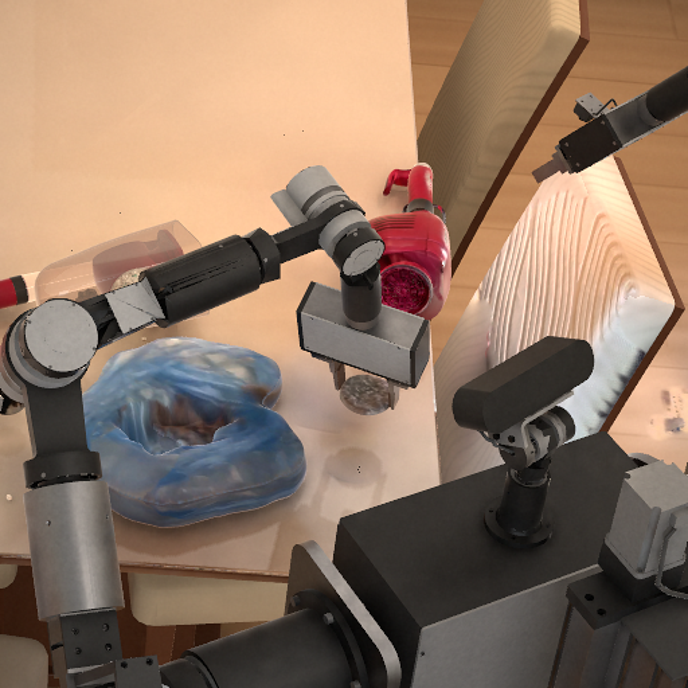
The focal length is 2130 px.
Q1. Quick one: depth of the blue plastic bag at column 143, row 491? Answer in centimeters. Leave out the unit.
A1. 235

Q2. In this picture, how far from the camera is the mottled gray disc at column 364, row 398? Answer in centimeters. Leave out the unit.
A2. 248

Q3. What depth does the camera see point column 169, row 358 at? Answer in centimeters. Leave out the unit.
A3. 255

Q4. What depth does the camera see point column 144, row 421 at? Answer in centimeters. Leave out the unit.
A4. 249

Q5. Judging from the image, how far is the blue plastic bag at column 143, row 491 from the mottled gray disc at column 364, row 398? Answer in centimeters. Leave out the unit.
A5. 30

